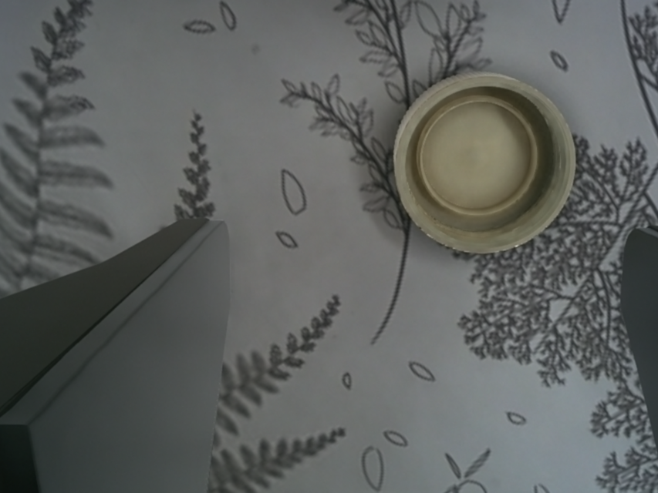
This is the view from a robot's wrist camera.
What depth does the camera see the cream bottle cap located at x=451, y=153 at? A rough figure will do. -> 16 cm
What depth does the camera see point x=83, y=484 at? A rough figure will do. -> 6 cm
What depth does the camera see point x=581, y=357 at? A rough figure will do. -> 17 cm
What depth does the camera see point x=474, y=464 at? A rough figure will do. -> 17 cm
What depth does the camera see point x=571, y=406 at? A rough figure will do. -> 17 cm
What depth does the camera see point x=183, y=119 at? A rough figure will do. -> 16 cm
